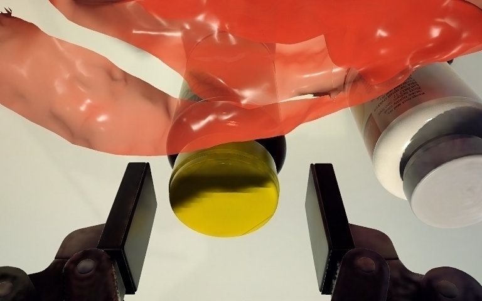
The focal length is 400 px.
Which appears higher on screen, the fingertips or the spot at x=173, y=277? The fingertips are higher in the photo.
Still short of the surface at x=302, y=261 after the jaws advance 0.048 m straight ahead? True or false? true
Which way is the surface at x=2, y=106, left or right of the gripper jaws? It's left for the surface at x=2, y=106.
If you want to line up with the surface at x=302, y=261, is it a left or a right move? right
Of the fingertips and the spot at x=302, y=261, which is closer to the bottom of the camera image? The spot at x=302, y=261 is closer to the bottom edge than the fingertips.
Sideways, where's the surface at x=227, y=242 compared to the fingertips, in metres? 0.007 m left, approximately.
